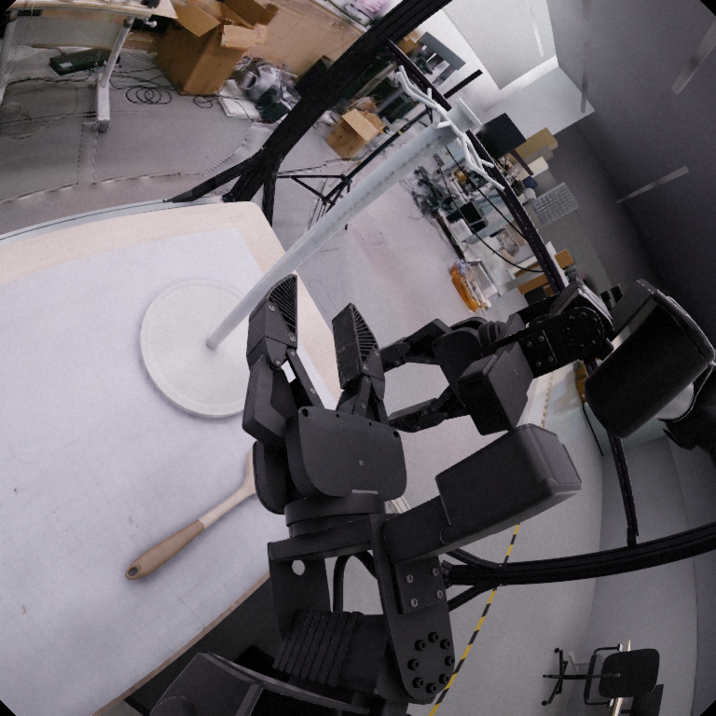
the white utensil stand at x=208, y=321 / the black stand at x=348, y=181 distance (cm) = 132.4
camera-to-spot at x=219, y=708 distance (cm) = 6.6
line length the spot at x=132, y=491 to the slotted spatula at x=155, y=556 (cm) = 8.0
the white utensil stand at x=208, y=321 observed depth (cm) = 46.0
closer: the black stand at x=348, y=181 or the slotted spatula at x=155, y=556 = slotted spatula
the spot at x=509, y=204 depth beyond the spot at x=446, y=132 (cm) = 65.3
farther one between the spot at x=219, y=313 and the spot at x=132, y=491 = spot at x=219, y=313
